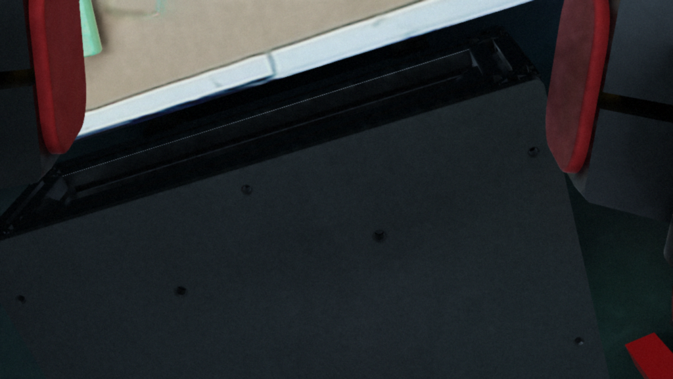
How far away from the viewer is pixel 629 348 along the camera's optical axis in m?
1.184

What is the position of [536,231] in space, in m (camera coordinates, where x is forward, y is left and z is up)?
(0.652, -0.172, -0.036)

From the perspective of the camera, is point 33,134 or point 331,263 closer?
point 33,134

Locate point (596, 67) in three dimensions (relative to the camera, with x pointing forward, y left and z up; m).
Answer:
(0.131, -0.045, 0.021)

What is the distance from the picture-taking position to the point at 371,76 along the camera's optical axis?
0.744 meters

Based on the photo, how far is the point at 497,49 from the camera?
70.6 centimetres

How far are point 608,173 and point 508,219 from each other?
0.524 m

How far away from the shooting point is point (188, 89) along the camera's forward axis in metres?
0.309

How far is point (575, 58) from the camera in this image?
141mm

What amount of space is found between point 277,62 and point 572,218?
1.370ft

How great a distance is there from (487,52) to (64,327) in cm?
46.5

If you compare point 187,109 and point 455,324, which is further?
point 187,109

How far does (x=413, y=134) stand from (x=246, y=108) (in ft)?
0.765

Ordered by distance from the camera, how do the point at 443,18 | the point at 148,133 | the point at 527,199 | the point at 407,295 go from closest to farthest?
the point at 443,18 → the point at 527,199 → the point at 407,295 → the point at 148,133

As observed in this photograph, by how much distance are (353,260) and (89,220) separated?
9.12 inches

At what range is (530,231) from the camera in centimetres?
65.3

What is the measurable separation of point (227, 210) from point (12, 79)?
52.1 cm

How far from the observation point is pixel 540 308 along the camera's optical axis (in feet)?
2.250

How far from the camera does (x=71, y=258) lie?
672mm

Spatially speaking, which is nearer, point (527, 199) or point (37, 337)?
point (527, 199)

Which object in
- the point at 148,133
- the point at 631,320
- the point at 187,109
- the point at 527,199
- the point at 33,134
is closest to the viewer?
the point at 33,134

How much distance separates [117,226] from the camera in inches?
25.89

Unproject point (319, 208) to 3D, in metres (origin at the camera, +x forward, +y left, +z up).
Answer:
(0.647, 0.014, -0.016)
